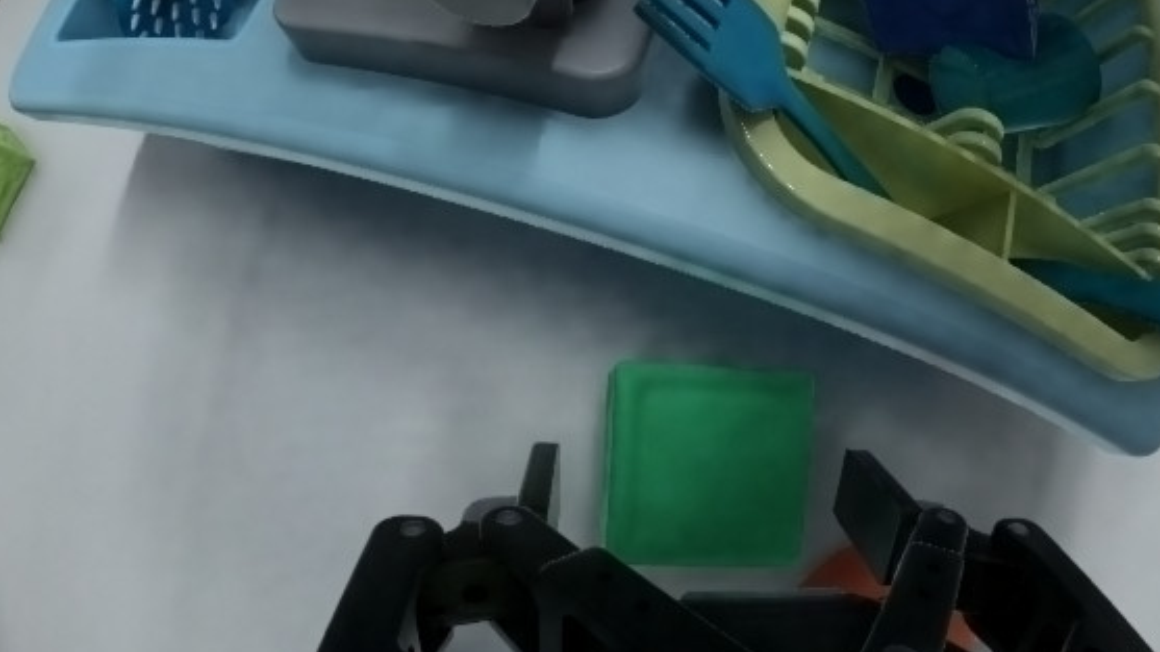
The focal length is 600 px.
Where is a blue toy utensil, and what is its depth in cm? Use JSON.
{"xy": [1125, 290], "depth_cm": 10.5}
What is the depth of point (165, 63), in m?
0.108
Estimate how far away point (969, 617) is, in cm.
11.5
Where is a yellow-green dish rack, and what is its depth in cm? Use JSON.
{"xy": [952, 215], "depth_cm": 13.0}
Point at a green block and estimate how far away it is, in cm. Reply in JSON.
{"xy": [667, 465], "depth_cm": 15.4}
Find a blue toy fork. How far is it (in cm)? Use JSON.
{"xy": [750, 63], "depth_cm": 9.3}
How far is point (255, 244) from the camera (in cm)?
20.5
